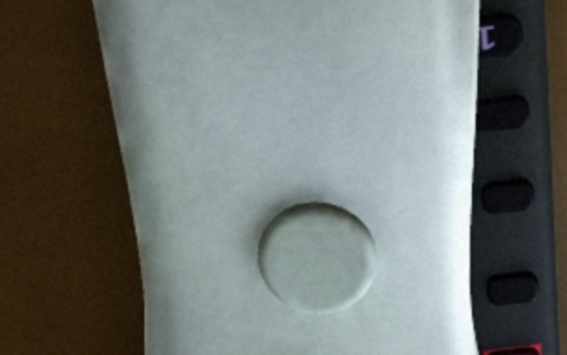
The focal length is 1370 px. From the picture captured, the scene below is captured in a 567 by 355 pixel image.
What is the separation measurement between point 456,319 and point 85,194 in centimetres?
7.4

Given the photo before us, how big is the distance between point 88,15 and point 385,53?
67mm

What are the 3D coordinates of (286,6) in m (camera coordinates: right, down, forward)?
(0.000, -0.019, 0.156)

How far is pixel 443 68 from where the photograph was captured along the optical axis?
0.158 metres

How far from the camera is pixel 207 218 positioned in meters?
0.165

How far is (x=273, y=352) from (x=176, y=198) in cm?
2.3

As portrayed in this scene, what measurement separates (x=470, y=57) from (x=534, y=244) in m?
0.044

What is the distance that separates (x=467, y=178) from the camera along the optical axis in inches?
6.42

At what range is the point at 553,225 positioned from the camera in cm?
19.4

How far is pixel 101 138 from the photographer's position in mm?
215

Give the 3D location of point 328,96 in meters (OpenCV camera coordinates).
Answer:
(0.005, -0.009, 0.158)

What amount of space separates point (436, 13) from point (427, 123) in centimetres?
1.3

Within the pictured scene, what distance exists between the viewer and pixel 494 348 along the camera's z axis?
0.651 ft

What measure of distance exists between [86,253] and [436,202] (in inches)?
3.04

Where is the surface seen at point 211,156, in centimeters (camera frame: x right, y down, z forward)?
(-0.8, -0.2, 16.3)

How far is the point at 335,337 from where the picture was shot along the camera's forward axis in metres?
0.168

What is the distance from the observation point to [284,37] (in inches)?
6.18

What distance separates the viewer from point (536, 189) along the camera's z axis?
0.191 m
